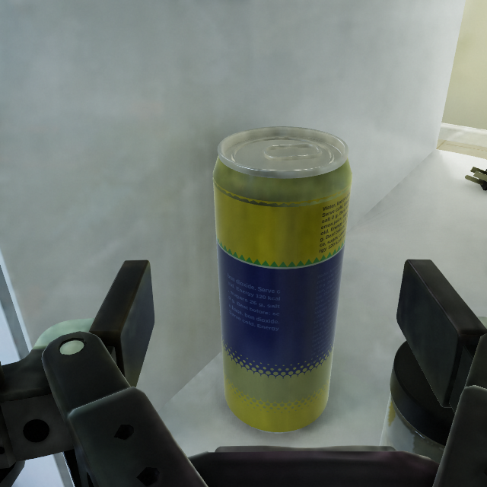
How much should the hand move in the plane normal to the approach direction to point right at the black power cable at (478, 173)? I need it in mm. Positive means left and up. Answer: -232, -68
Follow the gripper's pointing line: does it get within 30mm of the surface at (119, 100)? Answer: nope
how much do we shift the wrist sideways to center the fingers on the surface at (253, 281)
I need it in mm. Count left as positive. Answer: +5
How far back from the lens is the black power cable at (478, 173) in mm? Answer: 490
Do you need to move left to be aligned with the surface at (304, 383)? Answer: nope
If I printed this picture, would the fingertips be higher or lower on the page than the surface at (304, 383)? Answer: higher
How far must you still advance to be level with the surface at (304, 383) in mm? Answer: 47
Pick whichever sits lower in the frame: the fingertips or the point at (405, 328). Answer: the point at (405, 328)
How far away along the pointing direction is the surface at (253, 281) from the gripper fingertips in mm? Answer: 41
